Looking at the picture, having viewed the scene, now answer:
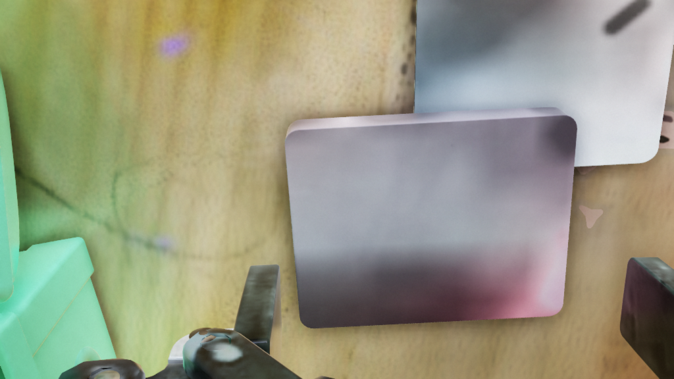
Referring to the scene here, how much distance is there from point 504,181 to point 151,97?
99 millimetres

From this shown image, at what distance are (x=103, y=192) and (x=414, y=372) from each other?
110 mm

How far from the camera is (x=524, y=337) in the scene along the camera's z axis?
20.1 cm

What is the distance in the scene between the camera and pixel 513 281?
183mm

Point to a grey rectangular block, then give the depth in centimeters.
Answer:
(466, 245), 17.9 centimeters

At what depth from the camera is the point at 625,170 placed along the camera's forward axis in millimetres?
185

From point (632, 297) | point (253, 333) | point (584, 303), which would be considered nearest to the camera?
point (253, 333)

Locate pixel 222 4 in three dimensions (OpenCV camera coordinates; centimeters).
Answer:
(-3.0, -4.9, 17.1)

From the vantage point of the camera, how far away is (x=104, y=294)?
7.72 inches

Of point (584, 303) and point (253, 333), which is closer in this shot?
point (253, 333)

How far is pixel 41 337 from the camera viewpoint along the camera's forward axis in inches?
5.99

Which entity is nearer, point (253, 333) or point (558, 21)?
point (253, 333)

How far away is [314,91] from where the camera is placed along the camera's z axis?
0.584ft

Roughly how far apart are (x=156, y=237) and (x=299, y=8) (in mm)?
78

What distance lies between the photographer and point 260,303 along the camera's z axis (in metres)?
0.13

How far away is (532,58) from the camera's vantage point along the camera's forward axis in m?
0.17

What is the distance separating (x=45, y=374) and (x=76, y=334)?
22 mm

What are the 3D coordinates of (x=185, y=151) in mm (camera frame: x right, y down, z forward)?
(-43, -11, 183)
